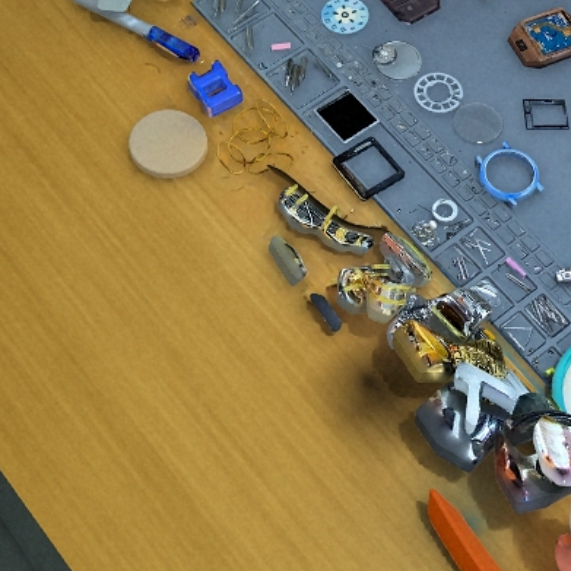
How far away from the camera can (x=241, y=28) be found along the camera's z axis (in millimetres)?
759

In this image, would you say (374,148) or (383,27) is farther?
(383,27)

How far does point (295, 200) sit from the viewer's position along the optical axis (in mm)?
675

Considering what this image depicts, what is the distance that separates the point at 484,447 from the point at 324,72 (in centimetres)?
31.8

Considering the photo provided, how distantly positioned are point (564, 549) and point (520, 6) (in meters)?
0.436

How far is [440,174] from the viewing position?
0.697 meters

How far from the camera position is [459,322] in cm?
60.3

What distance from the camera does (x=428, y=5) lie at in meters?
0.765

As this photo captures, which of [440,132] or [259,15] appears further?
[259,15]

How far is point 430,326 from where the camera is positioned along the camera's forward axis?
610 mm

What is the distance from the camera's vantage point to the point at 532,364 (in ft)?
2.067

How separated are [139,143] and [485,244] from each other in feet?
0.839

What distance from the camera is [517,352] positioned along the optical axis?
0.635 metres

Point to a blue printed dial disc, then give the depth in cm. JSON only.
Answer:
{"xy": [342, 10], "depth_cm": 76.3}

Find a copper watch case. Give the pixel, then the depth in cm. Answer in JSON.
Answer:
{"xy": [551, 41], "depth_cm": 73.9}

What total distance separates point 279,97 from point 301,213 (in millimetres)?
110

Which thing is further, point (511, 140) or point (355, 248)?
point (511, 140)

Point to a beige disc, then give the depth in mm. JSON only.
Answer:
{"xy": [167, 136], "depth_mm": 711}

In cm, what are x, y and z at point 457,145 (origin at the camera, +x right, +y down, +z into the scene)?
(12.6, -10.2, 70.9)

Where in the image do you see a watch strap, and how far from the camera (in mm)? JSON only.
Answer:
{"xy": [295, 206], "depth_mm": 672}

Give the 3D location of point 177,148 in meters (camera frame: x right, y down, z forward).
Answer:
(-0.077, -0.097, 0.707)
